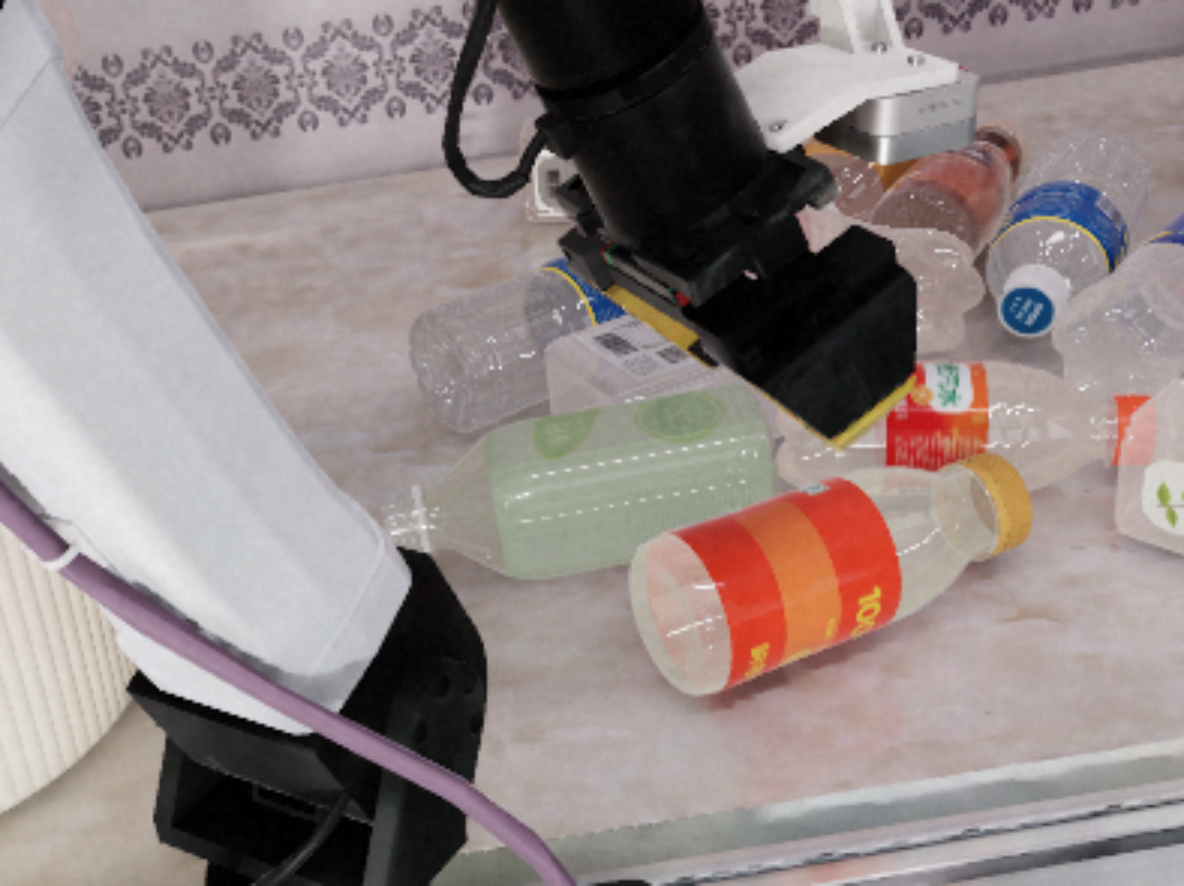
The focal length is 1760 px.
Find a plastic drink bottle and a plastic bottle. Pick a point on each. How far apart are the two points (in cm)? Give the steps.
Plastic drink bottle: pixel (1089, 208), depth ≈ 85.6 cm
Plastic bottle: pixel (906, 527), depth ≈ 65.1 cm
Offset across the image ≈ 20.8 cm
Depth offset = 85.6 - 65.1 = 20.5 cm
Straight-line distance = √(offset across the image² + depth offset²) = √(20.8² + 20.5²) = 29.2 cm
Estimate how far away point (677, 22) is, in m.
0.515
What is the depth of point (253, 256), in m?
1.101
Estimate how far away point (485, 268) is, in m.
1.039
